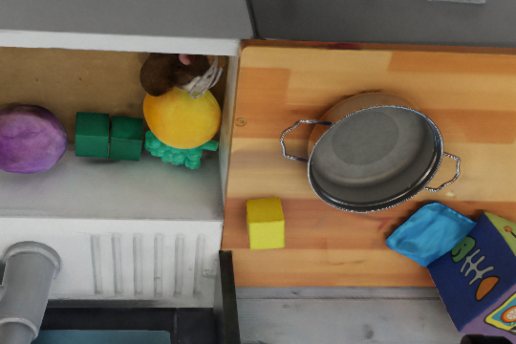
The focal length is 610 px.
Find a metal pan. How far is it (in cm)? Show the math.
Position in the image: (356, 139)
Endpoints: (308, 180), (436, 126)
Size in the image = √((436 − 308)² + (180 − 126)²) = 139 px
True size ≈ 9.9 cm
Depth = focal length × true size / size in the image = 610 × 9.9 / 139 = 43.4 cm
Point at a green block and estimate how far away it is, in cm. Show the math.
Position in the image: (120, 140)
Endpoints: (124, 160), (127, 116)
Size in the image = √((127 − 124)² + (160 − 116)²) = 44 px
True size ≈ 4.1 cm
Depth = focal length × true size / size in the image = 610 × 4.1 / 44 = 56.8 cm
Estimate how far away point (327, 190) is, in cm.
47.5
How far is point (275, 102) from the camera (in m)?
0.45
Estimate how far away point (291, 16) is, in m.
0.47
